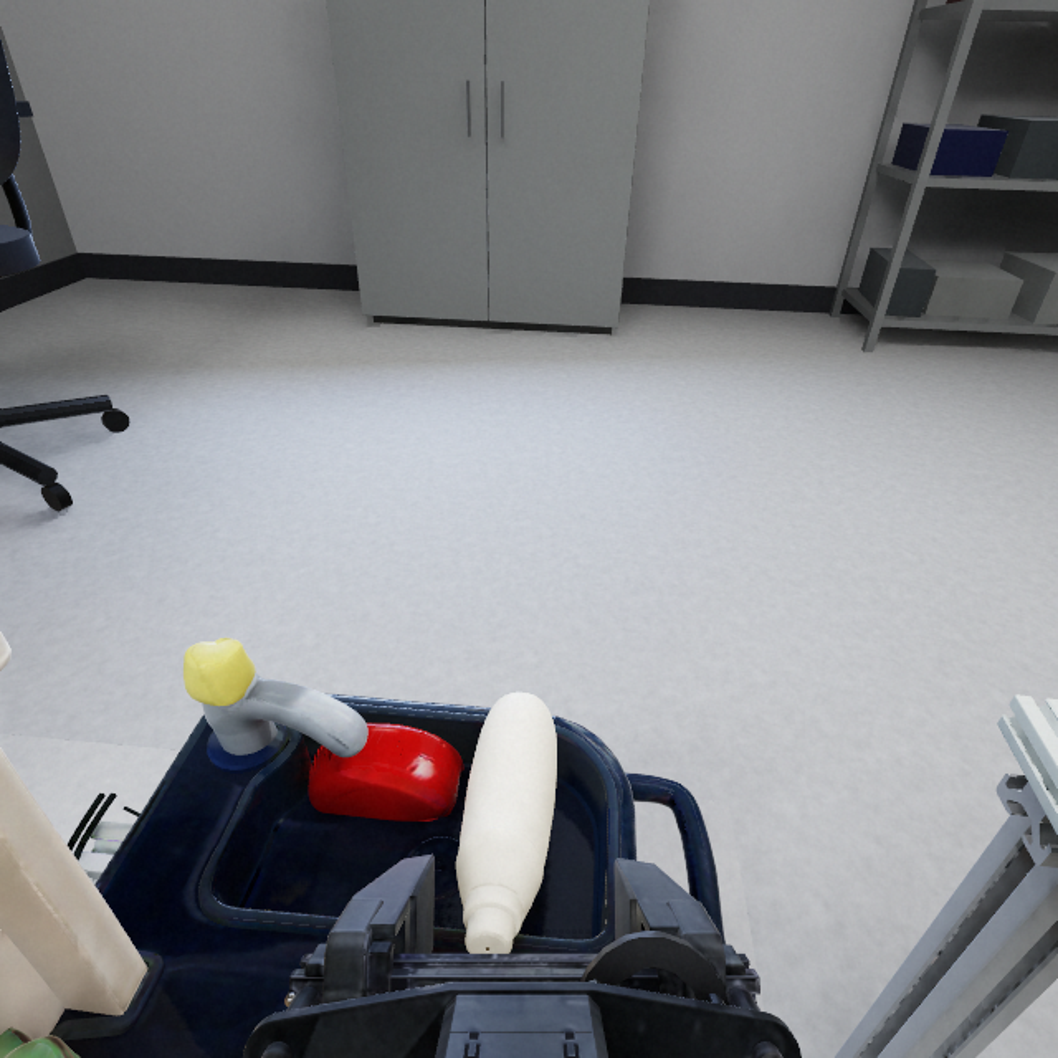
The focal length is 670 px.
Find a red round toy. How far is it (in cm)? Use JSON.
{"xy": [419, 777], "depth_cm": 26.3}
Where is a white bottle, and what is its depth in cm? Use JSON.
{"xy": [495, 900], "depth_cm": 19.3}
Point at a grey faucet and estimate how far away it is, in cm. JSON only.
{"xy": [225, 706], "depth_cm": 24.6}
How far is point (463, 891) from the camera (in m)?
0.201
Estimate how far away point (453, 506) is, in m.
1.417
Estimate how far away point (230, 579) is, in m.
1.201
